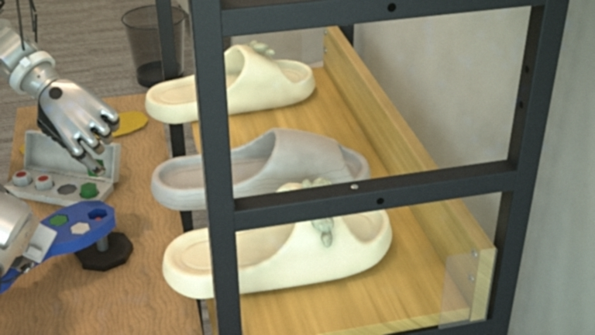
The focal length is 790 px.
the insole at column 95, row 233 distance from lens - 965 mm
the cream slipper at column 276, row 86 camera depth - 1147 mm
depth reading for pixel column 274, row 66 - 1144 mm
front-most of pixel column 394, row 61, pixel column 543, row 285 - pixel column 543, row 285
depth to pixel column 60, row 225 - 971 mm
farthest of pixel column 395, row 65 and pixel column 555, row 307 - pixel column 395, row 65
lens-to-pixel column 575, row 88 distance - 674 mm
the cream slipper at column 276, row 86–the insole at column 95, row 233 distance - 345 mm
